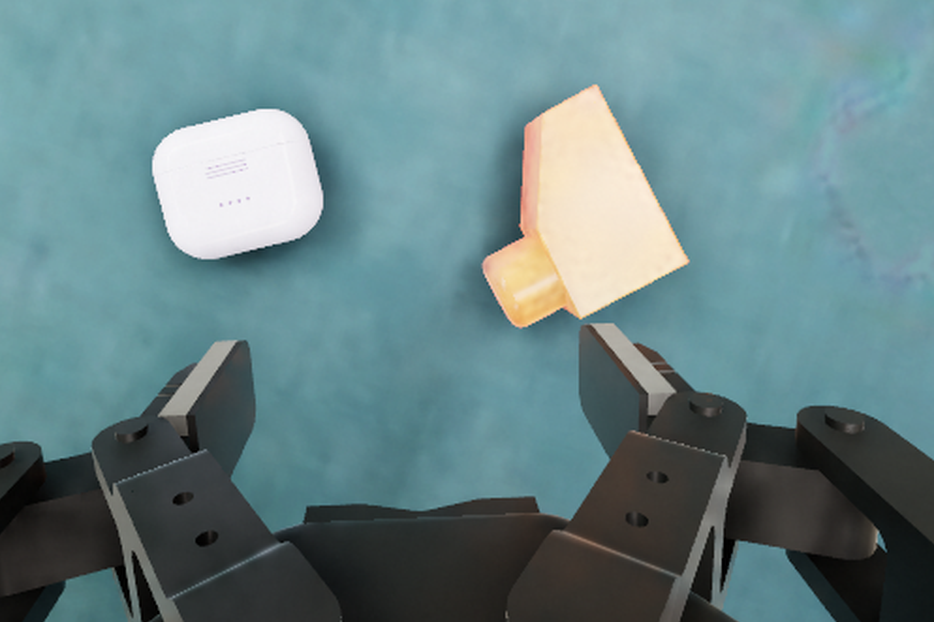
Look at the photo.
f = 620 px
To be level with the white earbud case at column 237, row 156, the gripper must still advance sixty-two millimetres.
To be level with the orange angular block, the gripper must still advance forty-nine millimetres.
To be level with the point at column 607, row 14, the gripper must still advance ninety-one millimetres.
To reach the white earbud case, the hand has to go left.
